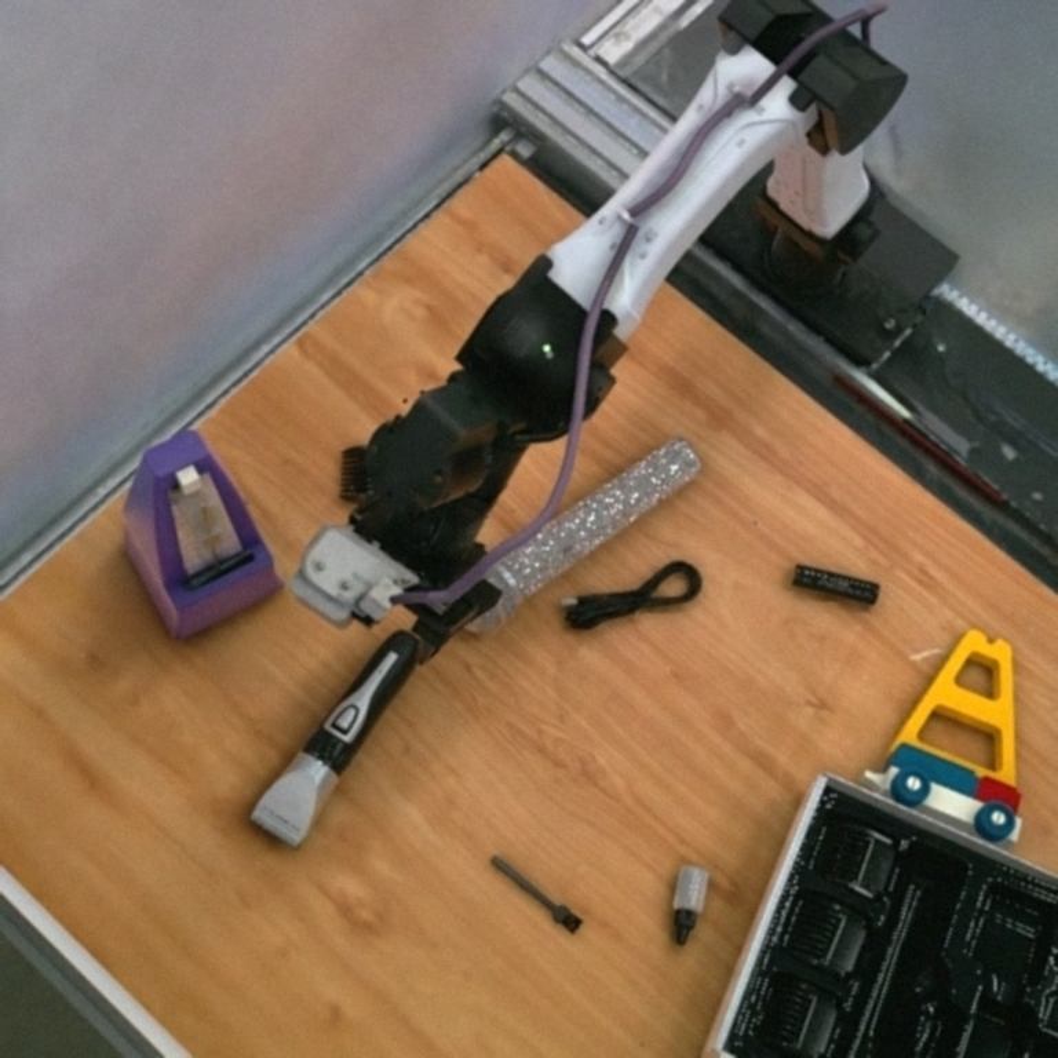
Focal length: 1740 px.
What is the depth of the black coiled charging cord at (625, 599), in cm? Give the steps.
True size ≈ 11.3 cm
Opposite edges: (565, 620), (701, 574)
Size in the image = sqrt((701 - 565)^2 + (620 - 574)^2) = 144 px
Depth = focal length * true size / size in the image = 1740 * 11.3 / 144 = 136.5 cm
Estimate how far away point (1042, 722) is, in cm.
134.4
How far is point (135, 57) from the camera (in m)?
1.069
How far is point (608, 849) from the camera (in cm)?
128.0
